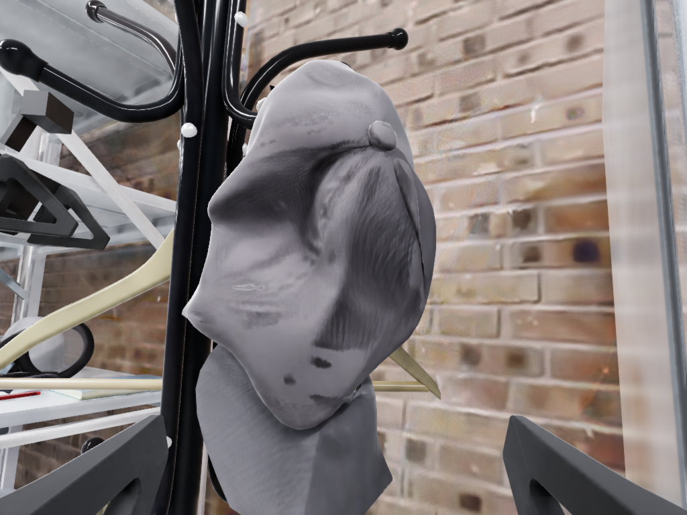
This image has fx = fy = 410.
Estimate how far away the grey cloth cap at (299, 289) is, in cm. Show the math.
Real span ~ 12.2 cm
Edge pixels: (202, 270), (422, 314)
Apparent span = sqrt((422 - 202)**2 + (314 - 270)**2) = 224 px
Depth = focal length * real span / apparent span = 410 * 12.2 / 224 = 22.3 cm
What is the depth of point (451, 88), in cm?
81.4
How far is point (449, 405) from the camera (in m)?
0.74
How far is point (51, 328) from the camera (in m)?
0.37
